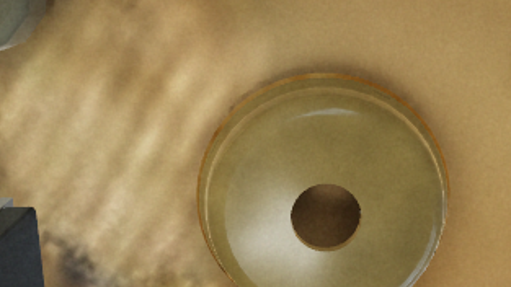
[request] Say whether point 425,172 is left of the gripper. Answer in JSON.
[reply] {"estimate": false}
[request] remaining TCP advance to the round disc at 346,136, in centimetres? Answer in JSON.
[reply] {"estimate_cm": 3.4}
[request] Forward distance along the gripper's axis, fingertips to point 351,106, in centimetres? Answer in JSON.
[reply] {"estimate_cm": 3.5}
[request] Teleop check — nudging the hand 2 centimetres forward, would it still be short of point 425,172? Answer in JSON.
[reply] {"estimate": true}
